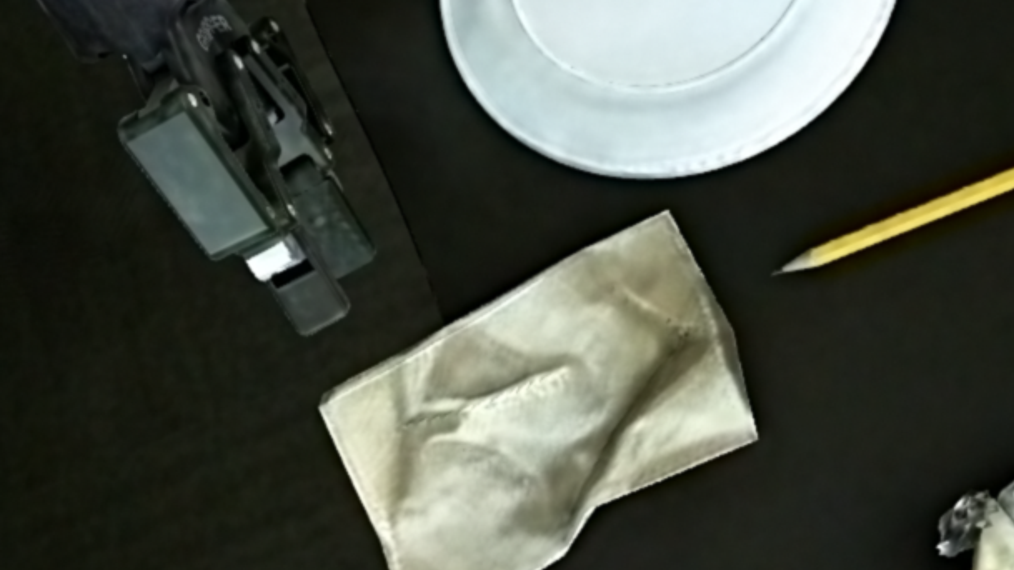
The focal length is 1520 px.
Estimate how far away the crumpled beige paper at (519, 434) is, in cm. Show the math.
Physical size ~ 15.9 cm
Endpoints: (369, 518), (727, 318)
Apparent size = sqrt((727 - 369)**2 + (518 - 318)**2) = 410 px
Depth = focal length * physical size / apparent size = 1520 * 15.9 / 410 = 58.9 cm
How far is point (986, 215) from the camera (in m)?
0.564
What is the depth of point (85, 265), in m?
1.488
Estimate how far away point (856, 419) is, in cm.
56.0
